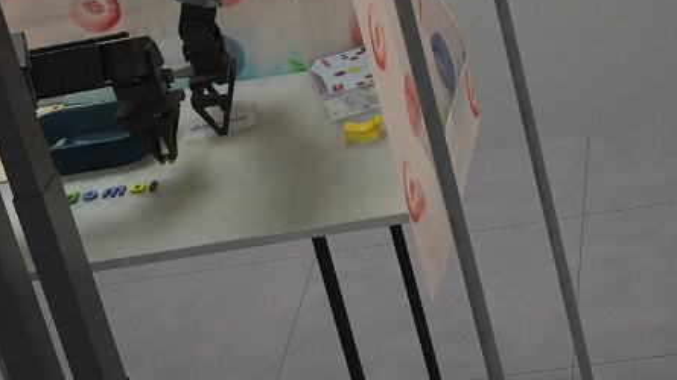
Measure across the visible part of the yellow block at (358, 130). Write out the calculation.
Physical size ≈ 5.5 cm
Opposite edges: (345, 134), (380, 126)
Apparent size = √((380 - 345)² + (134 - 126)²) = 36 px
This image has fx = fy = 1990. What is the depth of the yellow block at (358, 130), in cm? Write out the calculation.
Distance from the camera = focal length · physical size / apparent size = 1990 · 5.5 / 36 = 304.0 cm
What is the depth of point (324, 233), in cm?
287.3
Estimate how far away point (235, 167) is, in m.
3.130
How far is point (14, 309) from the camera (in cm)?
278.4
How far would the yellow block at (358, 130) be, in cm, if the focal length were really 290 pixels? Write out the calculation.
Distance from the camera = focal length · physical size / apparent size = 290 · 5.5 / 36 = 44.3 cm
